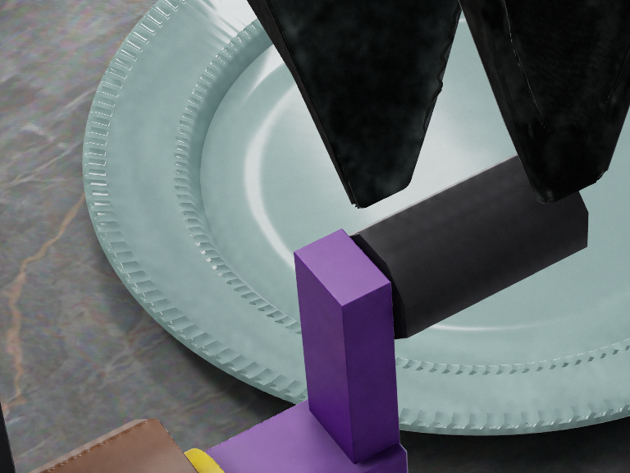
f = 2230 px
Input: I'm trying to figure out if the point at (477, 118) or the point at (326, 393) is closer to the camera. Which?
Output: the point at (326, 393)
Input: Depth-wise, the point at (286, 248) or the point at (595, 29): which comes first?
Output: the point at (595, 29)
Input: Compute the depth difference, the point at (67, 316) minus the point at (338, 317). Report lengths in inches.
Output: roughly 8.9 inches
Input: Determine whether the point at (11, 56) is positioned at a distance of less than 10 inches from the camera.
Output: no
